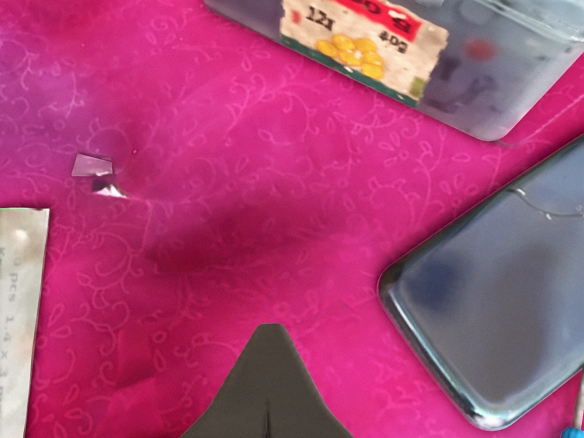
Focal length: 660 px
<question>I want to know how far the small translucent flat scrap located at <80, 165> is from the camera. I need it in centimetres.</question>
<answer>About 24.2 centimetres</answer>
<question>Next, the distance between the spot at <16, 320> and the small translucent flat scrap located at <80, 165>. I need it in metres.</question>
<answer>About 0.059 metres</answer>
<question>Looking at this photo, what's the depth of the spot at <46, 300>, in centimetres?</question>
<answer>About 22.5 centimetres</answer>
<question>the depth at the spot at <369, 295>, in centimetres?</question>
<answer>About 23.5 centimetres</answer>
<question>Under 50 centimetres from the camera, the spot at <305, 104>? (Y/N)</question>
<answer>Y</answer>
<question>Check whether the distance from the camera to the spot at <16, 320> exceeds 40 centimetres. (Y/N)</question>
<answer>N</answer>
